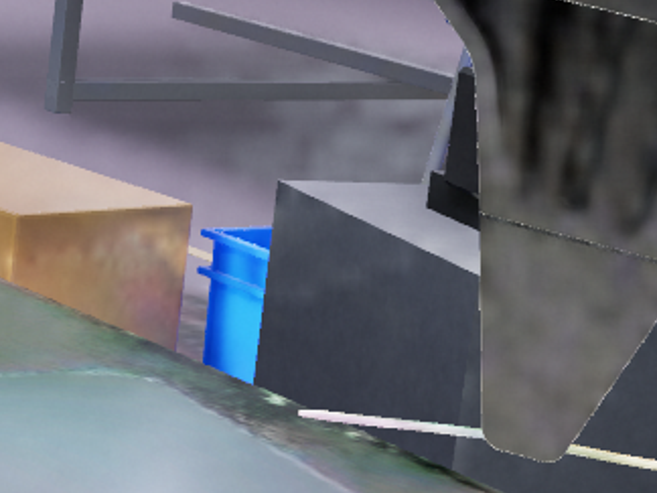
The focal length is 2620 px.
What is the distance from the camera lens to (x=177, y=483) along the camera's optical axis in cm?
55.8

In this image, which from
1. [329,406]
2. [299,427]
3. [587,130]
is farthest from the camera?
[329,406]

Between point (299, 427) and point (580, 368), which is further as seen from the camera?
point (299, 427)

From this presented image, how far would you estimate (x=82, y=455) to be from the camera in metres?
0.570

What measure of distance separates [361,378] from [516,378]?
21.23 inches

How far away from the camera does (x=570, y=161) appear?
1.091ft

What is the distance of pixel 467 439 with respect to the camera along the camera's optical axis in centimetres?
83.3

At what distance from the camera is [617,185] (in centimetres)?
33.1

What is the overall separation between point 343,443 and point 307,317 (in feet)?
1.031

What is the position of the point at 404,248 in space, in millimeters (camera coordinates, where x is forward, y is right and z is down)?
(860, 25, 1)

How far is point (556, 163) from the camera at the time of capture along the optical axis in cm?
33.2

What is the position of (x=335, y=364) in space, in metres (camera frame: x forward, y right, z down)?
(0.900, 0.002, 0.040)

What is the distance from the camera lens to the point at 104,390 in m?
0.625

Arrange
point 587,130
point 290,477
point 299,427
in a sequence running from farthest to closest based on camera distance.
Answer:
point 299,427, point 290,477, point 587,130

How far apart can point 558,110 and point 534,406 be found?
0.041 m

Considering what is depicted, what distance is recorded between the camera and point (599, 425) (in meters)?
0.856

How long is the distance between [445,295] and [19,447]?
288 mm

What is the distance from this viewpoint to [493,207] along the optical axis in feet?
1.101

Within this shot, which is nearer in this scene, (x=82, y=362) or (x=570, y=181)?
(x=570, y=181)

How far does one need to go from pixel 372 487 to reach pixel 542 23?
0.261 m

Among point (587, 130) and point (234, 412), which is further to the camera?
point (234, 412)

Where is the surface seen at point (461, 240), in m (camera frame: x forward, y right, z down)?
(0.872, 0.044, -0.002)

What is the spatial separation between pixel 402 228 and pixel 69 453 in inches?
12.75
